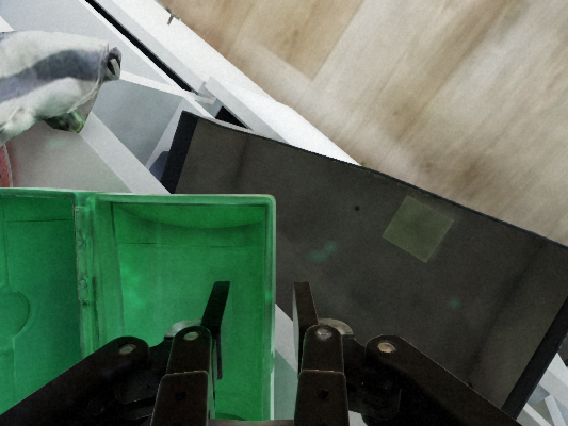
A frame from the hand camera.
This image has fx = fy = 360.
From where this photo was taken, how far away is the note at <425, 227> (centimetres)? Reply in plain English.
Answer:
The note at <425, 227> sits 33.9cm from the camera.
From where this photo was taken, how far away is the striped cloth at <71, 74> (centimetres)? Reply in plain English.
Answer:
The striped cloth at <71, 74> sits 22.3cm from the camera.
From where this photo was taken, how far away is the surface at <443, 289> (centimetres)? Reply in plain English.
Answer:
The surface at <443, 289> sits 33.6cm from the camera.
